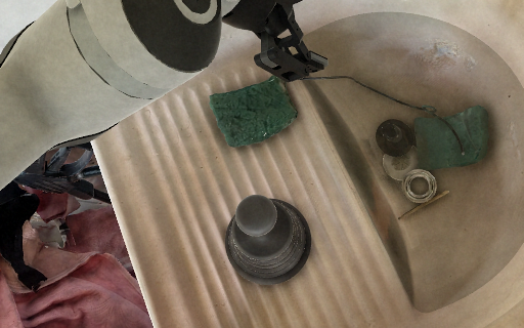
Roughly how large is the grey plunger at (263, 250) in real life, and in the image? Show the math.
Actual span: about 11.0 cm
Edge pixels: (249, 280), (287, 201)
Apparent span = sqrt((287 - 249)^2 + (280 - 201)^2) = 88 px
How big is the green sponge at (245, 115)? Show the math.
Actual span: about 10.5 cm
Edge pixels: (217, 124), (291, 101)
Apparent span = sqrt((291 - 217)^2 + (124 - 101)^2) = 77 px
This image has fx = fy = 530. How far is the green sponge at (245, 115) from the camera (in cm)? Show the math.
Distance from the camera = focal length * actual span / apparent span = 530 * 10.5 / 77 = 72.3 cm
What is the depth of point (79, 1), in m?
0.332
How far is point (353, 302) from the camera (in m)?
0.651
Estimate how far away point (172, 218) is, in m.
0.708
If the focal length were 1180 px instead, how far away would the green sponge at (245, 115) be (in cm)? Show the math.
Distance from the camera = focal length * actual span / apparent span = 1180 * 10.5 / 77 = 160.9 cm
